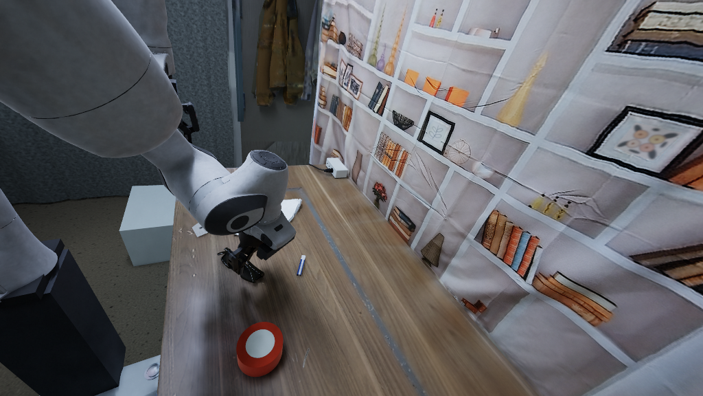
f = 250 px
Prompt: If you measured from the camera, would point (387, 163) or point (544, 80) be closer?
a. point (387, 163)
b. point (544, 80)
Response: b.

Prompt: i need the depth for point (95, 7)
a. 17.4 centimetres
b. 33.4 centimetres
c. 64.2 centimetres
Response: a.

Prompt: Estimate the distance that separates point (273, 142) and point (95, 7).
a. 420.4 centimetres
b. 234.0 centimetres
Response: b.

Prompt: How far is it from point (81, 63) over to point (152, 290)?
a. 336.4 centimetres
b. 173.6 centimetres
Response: b.

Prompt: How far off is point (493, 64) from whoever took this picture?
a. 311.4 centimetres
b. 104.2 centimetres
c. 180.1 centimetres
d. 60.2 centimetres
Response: d.

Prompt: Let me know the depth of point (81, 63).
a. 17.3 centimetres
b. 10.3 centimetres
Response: a.

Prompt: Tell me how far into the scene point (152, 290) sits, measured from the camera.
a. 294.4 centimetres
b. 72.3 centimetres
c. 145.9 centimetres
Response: c.

